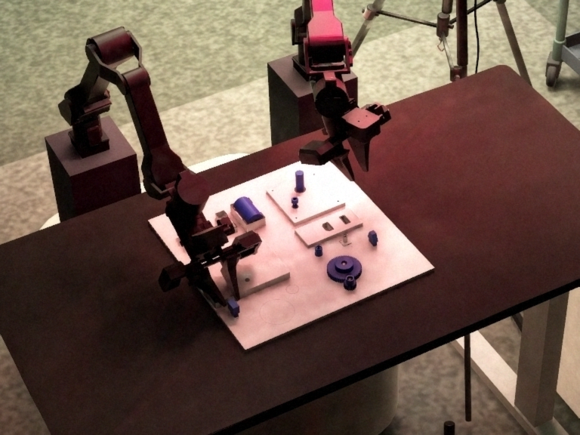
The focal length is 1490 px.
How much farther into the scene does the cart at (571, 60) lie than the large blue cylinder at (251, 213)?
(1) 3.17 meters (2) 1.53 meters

2

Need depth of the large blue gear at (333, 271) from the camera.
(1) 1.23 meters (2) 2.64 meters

2

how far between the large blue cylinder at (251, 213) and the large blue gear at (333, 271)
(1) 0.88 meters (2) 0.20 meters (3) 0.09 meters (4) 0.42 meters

2

